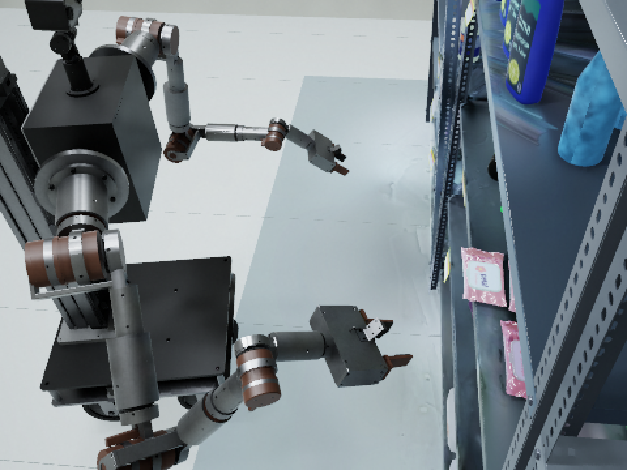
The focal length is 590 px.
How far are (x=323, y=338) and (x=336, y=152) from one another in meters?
1.138

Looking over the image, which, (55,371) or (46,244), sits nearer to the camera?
(46,244)

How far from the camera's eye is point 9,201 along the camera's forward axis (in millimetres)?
1496

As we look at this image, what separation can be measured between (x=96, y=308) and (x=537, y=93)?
1.339 meters

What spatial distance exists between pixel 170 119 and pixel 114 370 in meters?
1.009

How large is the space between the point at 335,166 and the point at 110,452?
124.8cm

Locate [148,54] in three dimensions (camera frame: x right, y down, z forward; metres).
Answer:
(-0.435, -0.478, 1.598)

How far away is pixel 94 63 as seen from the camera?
4.630 ft

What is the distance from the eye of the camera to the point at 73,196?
45.27 inches

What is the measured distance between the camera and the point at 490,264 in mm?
1266

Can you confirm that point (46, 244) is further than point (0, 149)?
No

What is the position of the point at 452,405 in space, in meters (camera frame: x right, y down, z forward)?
(0.428, 0.524, 1.796)

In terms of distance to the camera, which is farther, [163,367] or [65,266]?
[163,367]

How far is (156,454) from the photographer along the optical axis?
40.66 inches

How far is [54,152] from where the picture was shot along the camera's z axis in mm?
1275

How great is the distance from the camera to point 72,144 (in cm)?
126.3

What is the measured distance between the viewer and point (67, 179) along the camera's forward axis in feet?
3.920
